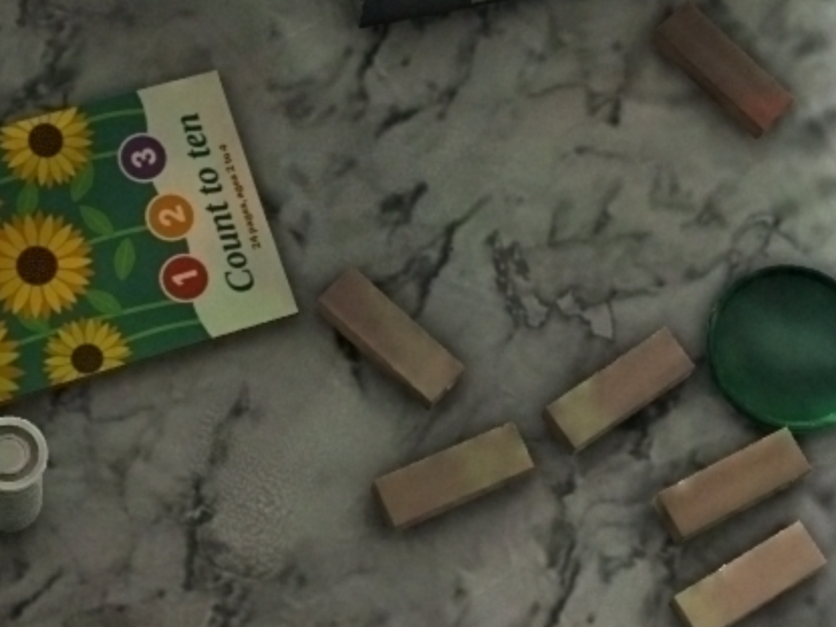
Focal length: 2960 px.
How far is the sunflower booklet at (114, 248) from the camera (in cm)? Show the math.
Actual size ≈ 13.0 cm
Edges: (72, 107), (149, 361)
Size in the image = √((149 - 72)² + (361 - 107)²) = 265 px
Distance from the camera = focal length · actual size / size in the image = 2960 · 13.0 / 265 = 145.2 cm
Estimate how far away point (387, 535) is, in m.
1.414
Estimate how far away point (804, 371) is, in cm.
146.9
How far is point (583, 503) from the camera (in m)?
1.434
